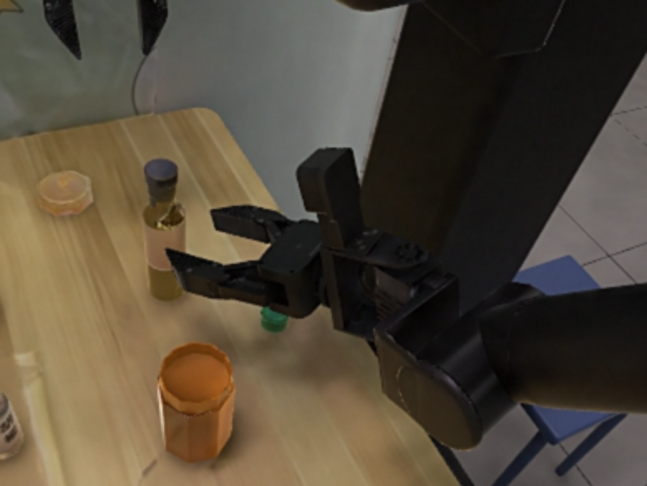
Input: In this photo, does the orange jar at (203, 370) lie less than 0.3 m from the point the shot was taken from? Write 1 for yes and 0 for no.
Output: 0
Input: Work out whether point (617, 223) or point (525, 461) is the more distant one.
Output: Point (617, 223)
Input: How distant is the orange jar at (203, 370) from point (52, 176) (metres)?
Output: 0.40 m
